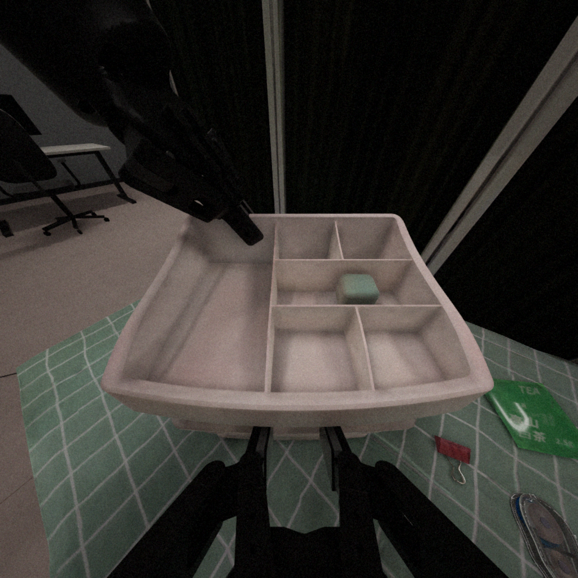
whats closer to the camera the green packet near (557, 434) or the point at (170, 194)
The point at (170, 194)
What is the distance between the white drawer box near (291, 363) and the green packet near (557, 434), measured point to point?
0.413 m
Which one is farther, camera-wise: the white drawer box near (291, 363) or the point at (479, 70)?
The point at (479, 70)
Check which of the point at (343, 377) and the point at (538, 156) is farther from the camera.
The point at (538, 156)
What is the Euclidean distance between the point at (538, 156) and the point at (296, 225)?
0.610 m
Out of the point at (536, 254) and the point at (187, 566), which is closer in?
The point at (187, 566)
